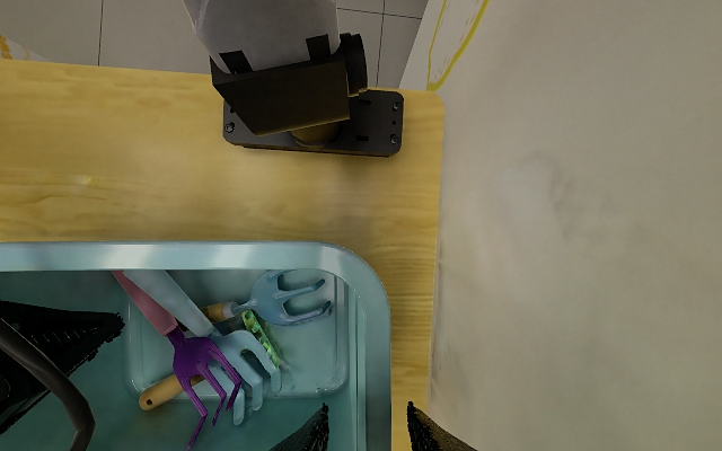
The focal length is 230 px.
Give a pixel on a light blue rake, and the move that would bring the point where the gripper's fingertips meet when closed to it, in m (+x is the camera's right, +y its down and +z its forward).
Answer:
[143,280], offset (-0.214, -0.058, 0.088)

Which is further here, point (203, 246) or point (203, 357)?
point (203, 357)

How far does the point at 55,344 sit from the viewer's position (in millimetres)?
155

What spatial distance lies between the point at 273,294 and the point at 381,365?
18.3cm

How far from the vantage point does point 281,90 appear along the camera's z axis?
122 mm

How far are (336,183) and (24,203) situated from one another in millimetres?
380

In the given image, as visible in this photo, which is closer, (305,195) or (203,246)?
(203,246)

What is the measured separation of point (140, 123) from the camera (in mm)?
278

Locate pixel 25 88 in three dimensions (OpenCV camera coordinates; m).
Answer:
(-0.403, -0.164, 0.273)

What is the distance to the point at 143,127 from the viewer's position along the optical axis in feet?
0.91

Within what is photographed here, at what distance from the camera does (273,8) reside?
88 mm

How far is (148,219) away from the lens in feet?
0.92

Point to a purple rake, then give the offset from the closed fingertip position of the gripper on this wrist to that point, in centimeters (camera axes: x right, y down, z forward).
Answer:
(197,357), offset (-18.0, 3.2, 11.3)

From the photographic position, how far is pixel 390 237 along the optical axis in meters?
0.29

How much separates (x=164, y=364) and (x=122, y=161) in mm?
255

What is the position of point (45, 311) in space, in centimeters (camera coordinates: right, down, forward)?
(-21.7, 5.9, 15.7)

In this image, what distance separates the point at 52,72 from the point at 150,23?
1.12 m

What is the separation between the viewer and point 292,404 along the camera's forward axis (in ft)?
0.90

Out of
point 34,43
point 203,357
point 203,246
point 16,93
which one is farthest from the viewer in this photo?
point 34,43
